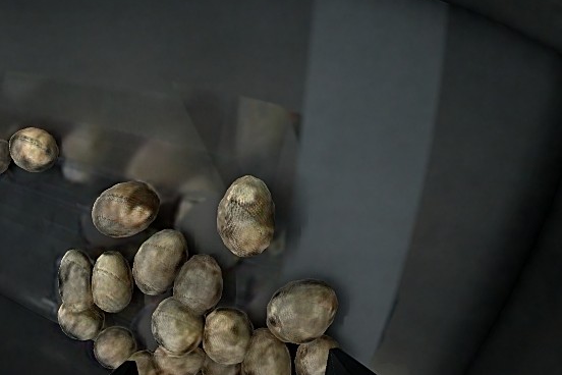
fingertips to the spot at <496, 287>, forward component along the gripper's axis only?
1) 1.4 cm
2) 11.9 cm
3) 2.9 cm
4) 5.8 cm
2
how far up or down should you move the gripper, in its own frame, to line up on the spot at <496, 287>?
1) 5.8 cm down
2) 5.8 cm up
1
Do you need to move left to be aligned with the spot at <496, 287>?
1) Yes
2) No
2
